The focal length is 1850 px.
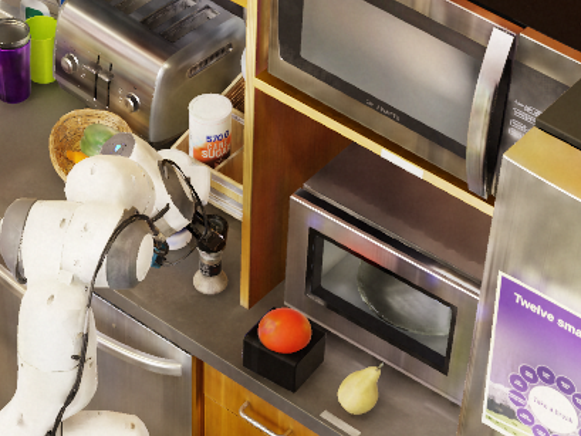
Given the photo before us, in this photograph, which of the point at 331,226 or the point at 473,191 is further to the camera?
the point at 331,226

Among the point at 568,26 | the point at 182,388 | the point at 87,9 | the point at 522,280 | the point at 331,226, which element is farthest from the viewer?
the point at 87,9

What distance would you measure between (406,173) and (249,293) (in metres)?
0.353

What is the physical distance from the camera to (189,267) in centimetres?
331.1

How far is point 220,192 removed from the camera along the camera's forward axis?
3386mm

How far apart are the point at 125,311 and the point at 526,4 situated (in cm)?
107.9

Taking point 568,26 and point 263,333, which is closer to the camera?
point 568,26

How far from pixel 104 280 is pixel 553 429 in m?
0.633

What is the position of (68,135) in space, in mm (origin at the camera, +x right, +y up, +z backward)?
(-422, 157, -3513)

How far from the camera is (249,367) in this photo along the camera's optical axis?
3.126 metres

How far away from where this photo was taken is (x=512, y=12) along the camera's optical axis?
250.6cm

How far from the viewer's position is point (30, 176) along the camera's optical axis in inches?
136.66

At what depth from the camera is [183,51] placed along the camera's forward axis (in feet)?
11.248

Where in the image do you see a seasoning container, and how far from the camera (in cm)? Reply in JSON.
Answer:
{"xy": [213, 276], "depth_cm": 324.2}

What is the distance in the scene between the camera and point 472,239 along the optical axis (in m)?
2.992

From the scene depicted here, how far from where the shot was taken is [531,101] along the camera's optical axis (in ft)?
8.277

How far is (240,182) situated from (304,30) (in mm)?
759

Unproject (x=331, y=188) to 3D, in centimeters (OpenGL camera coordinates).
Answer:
(6.8, 4.9, -306.6)
